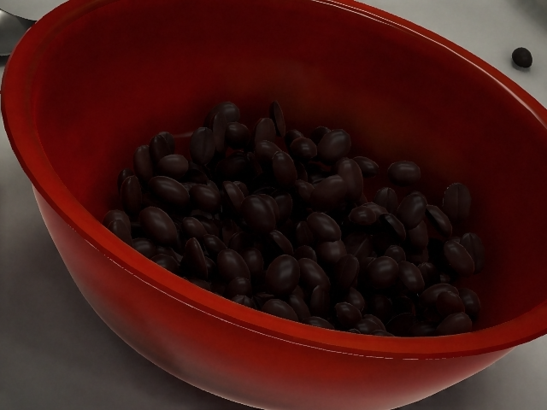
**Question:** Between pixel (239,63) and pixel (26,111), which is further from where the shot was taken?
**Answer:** It's pixel (239,63).

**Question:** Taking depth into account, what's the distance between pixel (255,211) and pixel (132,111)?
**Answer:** Looks like 5.3 centimeters.

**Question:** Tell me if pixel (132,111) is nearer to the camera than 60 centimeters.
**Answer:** Yes

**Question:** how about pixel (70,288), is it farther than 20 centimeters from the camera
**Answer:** Yes

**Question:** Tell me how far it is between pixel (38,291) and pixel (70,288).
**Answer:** 0.9 centimeters or so.

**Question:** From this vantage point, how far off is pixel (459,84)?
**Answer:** Approximately 45.1 centimeters.

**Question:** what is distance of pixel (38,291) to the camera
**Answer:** 40.6 centimeters, roughly.

